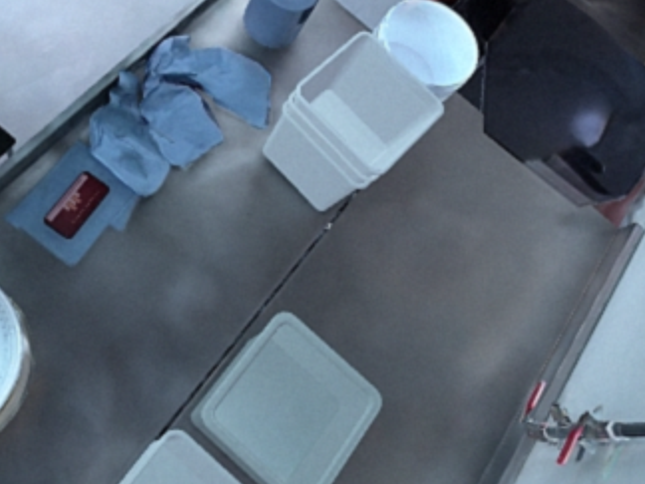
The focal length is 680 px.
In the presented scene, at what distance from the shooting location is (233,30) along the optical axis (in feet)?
5.37

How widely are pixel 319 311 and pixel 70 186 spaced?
1.980 feet

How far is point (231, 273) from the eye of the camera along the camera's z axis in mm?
1475

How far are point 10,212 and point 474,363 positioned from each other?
1069 mm

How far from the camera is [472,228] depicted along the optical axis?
5.659 feet

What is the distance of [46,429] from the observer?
1.27m

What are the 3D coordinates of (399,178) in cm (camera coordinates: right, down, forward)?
(18.3, -15.9, 168.9)

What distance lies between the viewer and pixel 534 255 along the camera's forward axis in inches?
69.52

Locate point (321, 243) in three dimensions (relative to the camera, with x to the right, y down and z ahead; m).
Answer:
(-0.005, 0.002, 1.569)

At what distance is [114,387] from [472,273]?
34.08 inches

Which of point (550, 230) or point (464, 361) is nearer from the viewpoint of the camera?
point (464, 361)

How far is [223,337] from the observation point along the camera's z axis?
143.4 cm

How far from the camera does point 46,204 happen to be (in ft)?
4.47

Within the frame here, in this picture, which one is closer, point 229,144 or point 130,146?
point 130,146

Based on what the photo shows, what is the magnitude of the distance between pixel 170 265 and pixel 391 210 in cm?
55.0

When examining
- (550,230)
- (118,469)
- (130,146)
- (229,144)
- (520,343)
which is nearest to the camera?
(118,469)

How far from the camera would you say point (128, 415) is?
1.33m
